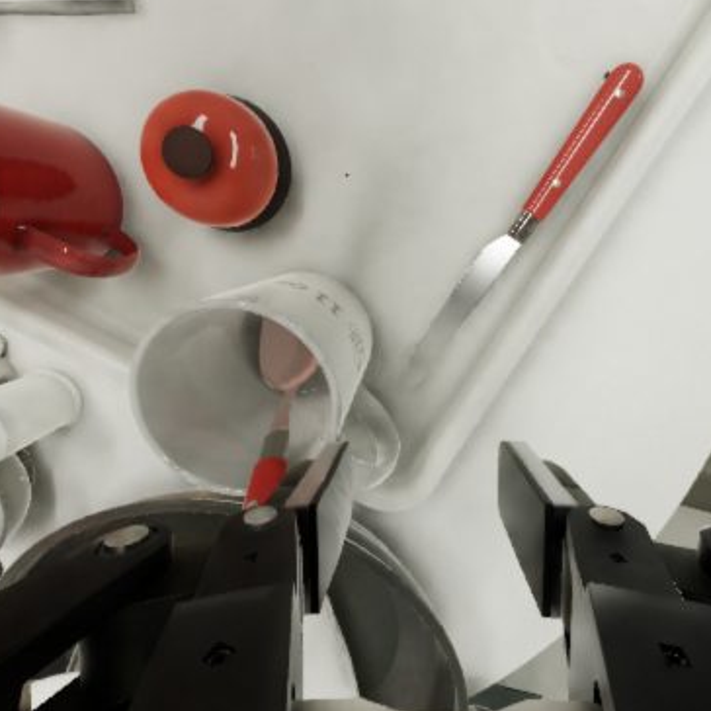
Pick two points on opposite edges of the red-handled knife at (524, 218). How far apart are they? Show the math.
Real span: about 20.7 cm
Edge pixels: (404, 384), (636, 66)
Span in pixels = sqrt((636 - 404)^2 + (384 - 66)^2) = 394 px
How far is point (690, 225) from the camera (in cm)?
22.4
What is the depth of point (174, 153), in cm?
17.4
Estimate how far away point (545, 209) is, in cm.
20.9
